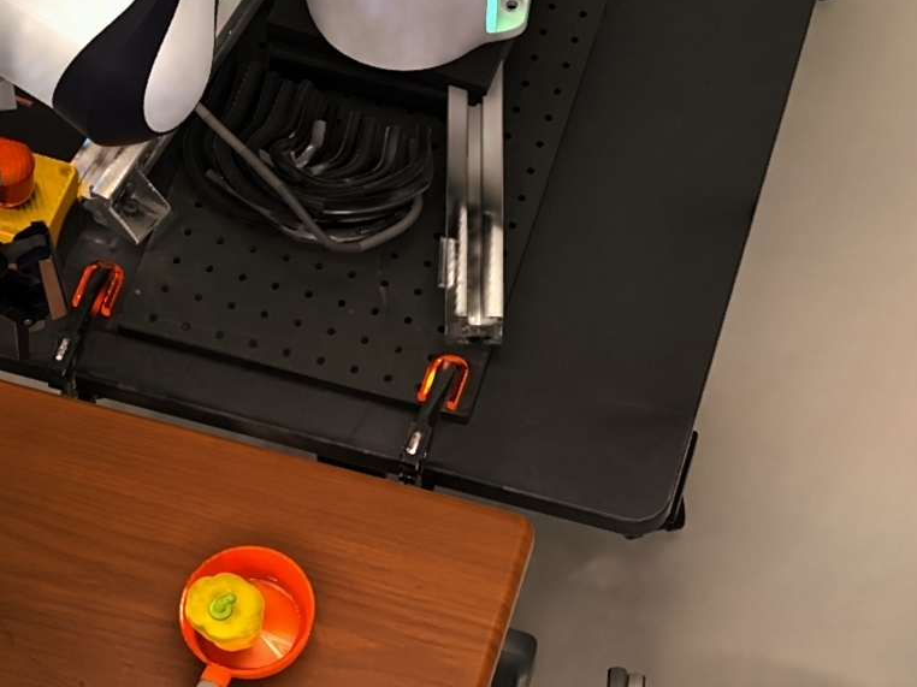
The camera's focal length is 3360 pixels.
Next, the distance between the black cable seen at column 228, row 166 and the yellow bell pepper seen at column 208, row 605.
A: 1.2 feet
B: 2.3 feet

A

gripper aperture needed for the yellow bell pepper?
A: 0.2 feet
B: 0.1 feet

A

